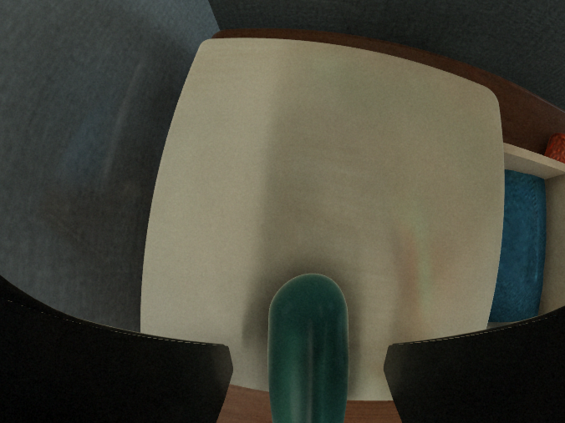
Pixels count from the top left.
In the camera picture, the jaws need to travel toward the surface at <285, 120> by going up.
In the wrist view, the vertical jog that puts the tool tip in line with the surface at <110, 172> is 5.8 centimeters up.
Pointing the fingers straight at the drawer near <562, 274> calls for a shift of 16.7 centimeters right and 0.1 centimeters up.
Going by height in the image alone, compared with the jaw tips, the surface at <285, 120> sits higher.
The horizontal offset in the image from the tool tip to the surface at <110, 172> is 15.2 centimeters left.
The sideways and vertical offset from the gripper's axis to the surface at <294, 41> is 0.6 centimeters left and 11.4 centimeters up.
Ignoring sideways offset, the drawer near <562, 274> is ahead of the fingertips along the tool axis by 3.6 centimeters.
